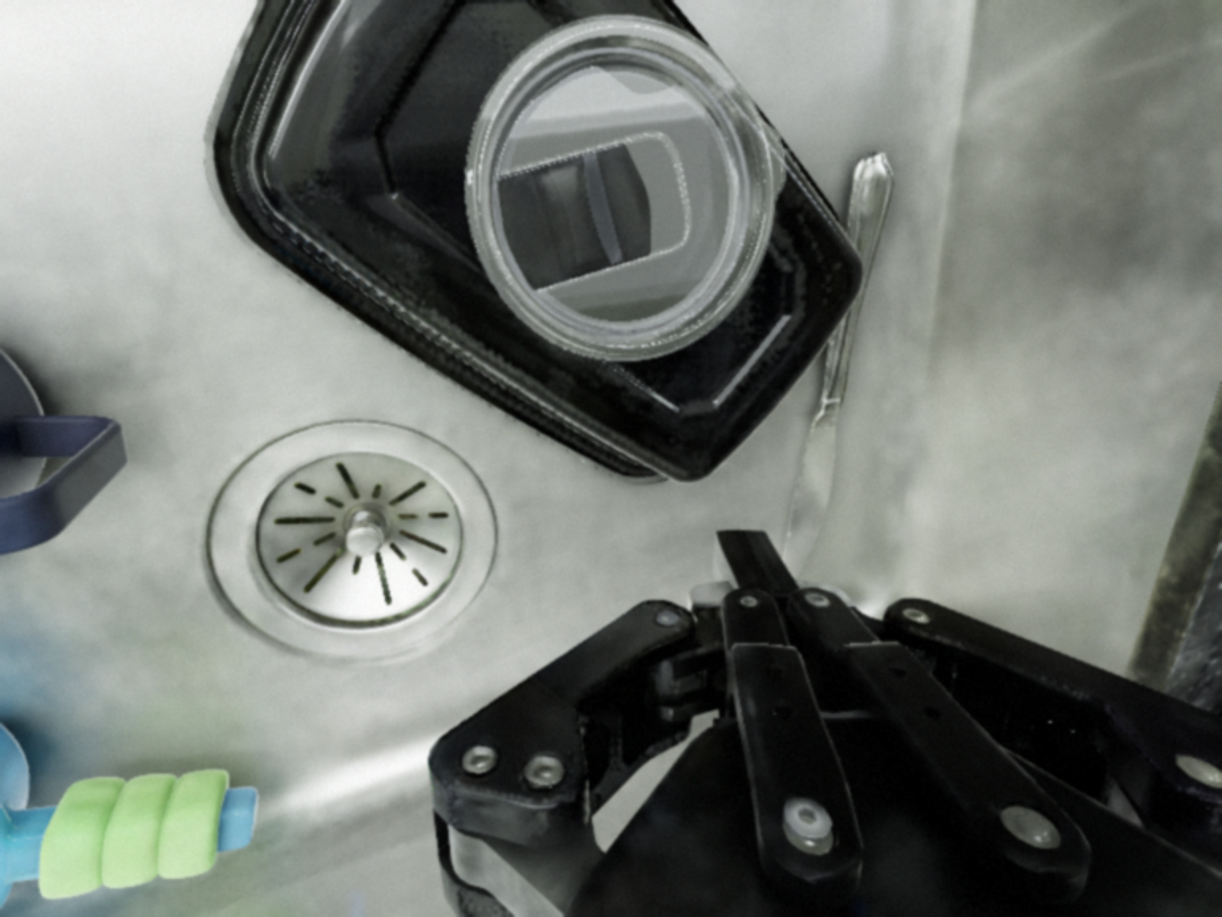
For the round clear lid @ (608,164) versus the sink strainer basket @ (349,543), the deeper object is the sink strainer basket.
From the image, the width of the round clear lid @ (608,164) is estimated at 8.7 centimeters.
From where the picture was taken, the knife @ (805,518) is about 31.7 centimeters away.
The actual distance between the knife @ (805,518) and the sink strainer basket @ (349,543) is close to 22.7 centimeters.
